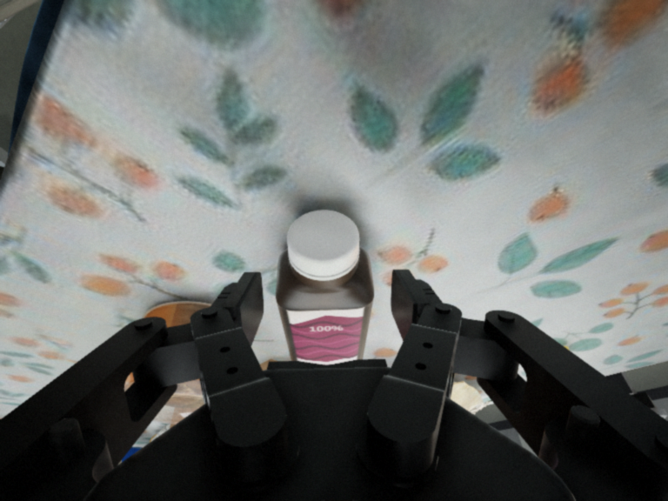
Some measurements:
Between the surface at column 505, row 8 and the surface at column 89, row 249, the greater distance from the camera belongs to the surface at column 89, row 249.
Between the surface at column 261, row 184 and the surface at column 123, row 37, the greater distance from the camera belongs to the surface at column 261, row 184.
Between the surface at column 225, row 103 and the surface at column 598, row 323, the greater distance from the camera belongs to the surface at column 598, row 323.
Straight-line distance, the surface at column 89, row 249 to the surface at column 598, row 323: 41.4 centimeters.
